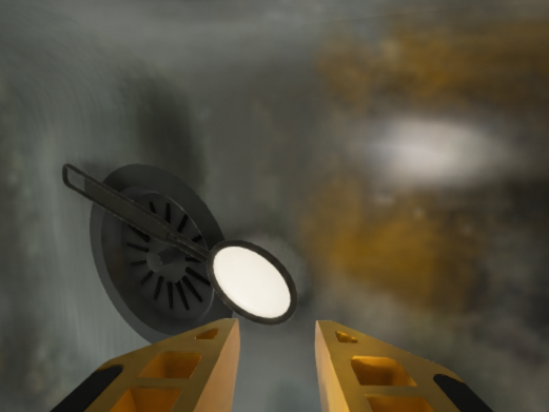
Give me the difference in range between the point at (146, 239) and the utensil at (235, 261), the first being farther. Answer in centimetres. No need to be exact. 5 centimeters
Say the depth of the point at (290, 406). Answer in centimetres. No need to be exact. 14 centimeters
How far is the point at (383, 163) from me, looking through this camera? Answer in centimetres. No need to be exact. 9 centimeters
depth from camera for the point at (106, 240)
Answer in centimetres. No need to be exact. 18 centimeters
